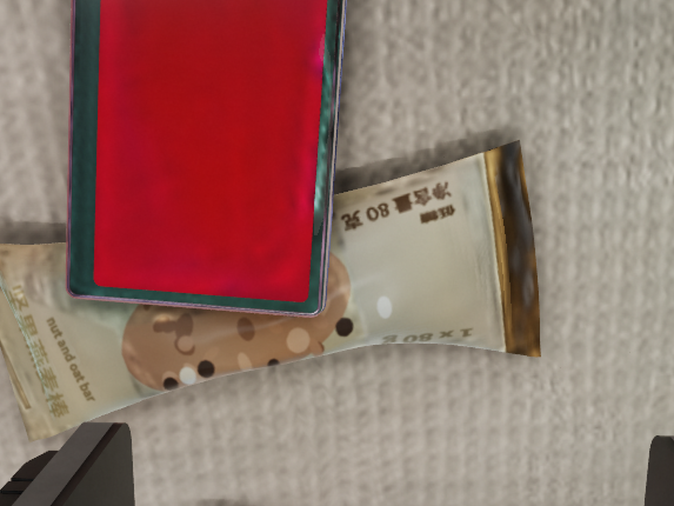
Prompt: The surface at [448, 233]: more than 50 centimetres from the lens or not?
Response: no

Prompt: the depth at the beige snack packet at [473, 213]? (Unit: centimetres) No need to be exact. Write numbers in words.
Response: twenty-eight centimetres

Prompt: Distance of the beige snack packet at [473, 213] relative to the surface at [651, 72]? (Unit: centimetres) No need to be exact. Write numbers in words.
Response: seven centimetres

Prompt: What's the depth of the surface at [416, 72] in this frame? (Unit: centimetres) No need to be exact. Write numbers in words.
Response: twenty-nine centimetres

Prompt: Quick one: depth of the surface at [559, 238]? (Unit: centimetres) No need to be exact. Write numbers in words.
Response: thirty-one centimetres

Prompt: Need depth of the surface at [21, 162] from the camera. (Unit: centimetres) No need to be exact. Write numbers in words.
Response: thirty centimetres

